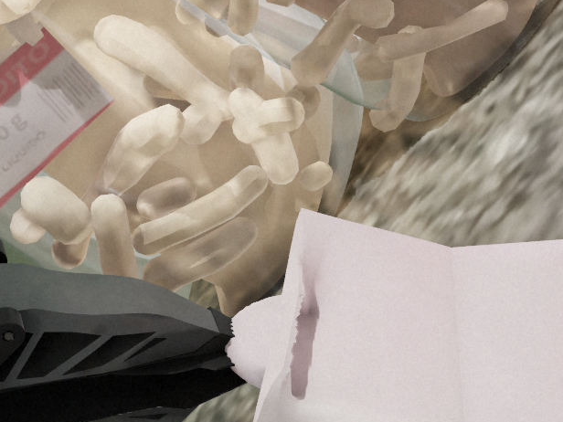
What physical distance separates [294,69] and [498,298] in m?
0.262

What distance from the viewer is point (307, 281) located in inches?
18.81

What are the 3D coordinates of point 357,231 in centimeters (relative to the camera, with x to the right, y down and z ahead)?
(2.1, 0.6, 49.7)

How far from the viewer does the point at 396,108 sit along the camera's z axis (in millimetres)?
723

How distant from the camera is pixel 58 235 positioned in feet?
2.334

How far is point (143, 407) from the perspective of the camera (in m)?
0.450

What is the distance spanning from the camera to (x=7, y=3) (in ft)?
2.225

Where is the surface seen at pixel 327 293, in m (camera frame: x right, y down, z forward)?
(0.012, 0.022, 0.479)

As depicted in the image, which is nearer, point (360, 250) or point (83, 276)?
point (83, 276)

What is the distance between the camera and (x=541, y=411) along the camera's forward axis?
435mm

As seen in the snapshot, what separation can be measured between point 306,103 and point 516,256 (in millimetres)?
245

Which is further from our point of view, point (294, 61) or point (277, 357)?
point (294, 61)

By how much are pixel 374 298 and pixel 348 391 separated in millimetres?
42

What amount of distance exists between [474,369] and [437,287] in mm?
37

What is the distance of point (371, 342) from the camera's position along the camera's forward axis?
46.0 centimetres

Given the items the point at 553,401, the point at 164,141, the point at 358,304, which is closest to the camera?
the point at 553,401

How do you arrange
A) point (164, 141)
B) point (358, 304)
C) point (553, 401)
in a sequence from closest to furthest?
point (553, 401) < point (358, 304) < point (164, 141)

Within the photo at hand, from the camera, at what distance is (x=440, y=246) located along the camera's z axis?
1.644 feet

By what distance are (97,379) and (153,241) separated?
0.861ft

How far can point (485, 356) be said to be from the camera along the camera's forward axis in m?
0.457

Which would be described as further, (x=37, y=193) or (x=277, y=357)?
(x=37, y=193)

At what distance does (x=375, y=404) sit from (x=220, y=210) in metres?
0.290

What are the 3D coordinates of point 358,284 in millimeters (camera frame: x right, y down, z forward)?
(20, 20, 481)
